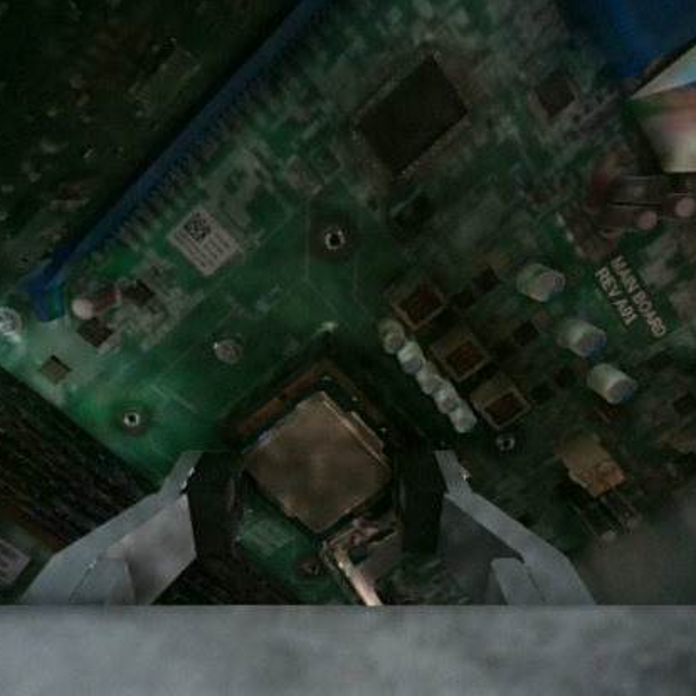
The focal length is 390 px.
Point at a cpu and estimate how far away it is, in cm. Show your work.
Position in the image: (352, 469)
Edge pixels: (270, 504), (373, 418)
Size in the image = sqrt((373 - 270)^2 + (504 - 418)^2) = 134 px
Physical size ≈ 3.7 cm
Distance from the camera = focal length * physical size / size in the image = 390 * 3.7 / 134 = 10.8 cm
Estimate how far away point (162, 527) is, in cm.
8.1
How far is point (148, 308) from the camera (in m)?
0.100
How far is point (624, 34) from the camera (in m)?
0.073
